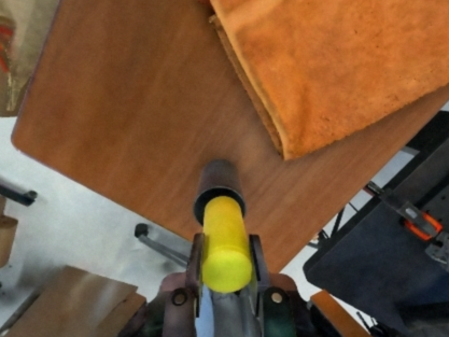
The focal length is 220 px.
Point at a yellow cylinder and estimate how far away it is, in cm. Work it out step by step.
Position in the image: (222, 222)
Opposite edges: (227, 197), (227, 292)
Size in the image = 292 - 197 = 95 px
True size: about 6.3 cm
Depth = focal length * true size / size in the image = 220 * 6.3 / 95 = 14.6 cm
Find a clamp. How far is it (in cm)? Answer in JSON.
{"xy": [417, 220], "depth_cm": 25.5}
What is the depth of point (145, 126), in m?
0.22
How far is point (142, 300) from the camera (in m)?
0.09
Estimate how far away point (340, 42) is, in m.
0.17
